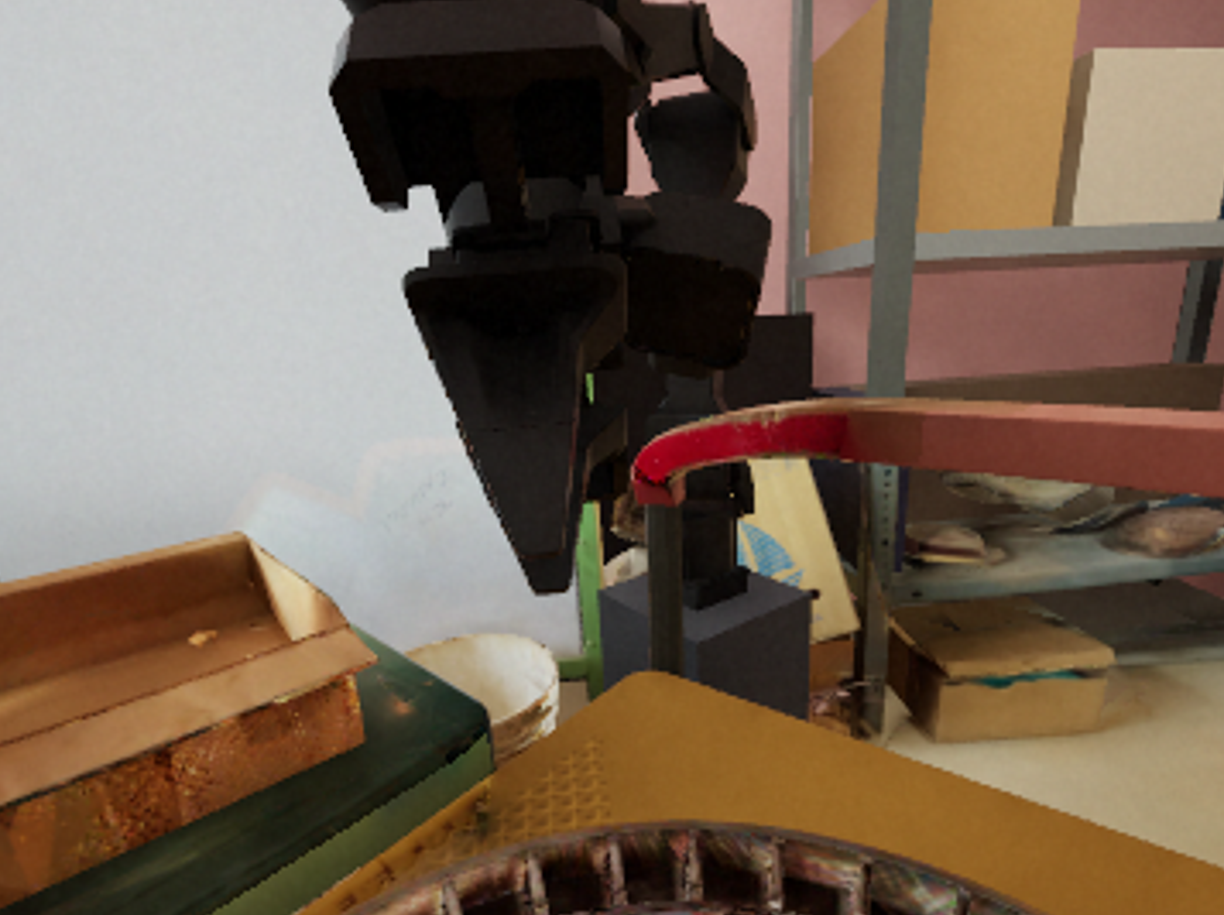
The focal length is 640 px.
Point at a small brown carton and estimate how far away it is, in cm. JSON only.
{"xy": [1016, 659], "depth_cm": 103.4}
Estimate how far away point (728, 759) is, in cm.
34.6
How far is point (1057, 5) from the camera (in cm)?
82.7
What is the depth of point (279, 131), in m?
0.772
